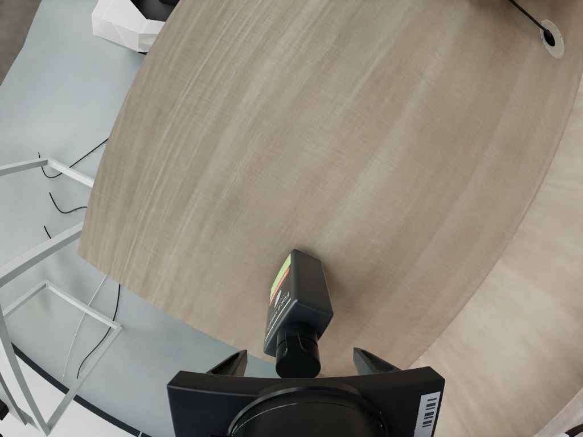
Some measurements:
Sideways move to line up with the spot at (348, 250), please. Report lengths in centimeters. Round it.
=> Right by 5 centimeters.
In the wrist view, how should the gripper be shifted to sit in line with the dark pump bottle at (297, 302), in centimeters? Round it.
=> Left by 0 centimeters, up by 4 centimeters.
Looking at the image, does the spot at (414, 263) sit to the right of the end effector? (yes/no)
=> Yes.
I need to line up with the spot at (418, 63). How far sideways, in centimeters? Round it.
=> Right by 12 centimeters.
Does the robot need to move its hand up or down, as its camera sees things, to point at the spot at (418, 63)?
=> Up.
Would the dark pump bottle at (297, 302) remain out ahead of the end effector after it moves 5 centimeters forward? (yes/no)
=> No.
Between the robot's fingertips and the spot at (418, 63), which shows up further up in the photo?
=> The spot at (418, 63).
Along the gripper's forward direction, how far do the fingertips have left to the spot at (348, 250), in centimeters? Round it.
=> 12 centimeters.
